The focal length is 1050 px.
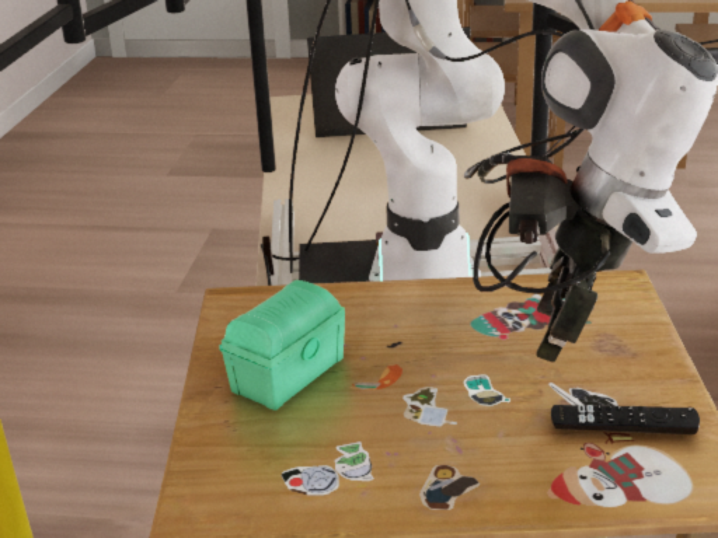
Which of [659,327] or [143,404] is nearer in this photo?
[659,327]

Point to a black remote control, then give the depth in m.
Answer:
(675,416), 1.128 m

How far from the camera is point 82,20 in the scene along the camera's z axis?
1.42m

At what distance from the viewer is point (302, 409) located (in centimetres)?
119.5

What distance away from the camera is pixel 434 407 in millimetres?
1189

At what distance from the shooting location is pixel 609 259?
105.7 cm

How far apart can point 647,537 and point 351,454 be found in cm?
140.0

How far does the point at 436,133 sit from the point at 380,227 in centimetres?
49.4

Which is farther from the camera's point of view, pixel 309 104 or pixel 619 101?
pixel 309 104

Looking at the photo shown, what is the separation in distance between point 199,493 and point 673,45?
63.7cm

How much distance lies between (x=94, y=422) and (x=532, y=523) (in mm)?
1937

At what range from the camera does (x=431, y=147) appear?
5.421ft

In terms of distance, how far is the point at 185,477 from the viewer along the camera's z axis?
1.10 m

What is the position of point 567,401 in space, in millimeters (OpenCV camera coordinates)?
(235, 150, 1189)

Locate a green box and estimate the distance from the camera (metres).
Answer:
(293, 331), 1.185 metres

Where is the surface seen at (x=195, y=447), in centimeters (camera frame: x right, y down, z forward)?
(-17.8, 19.4, 114.3)

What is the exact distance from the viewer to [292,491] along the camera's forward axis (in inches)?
42.27

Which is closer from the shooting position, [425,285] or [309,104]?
[425,285]

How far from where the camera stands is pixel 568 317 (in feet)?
3.45
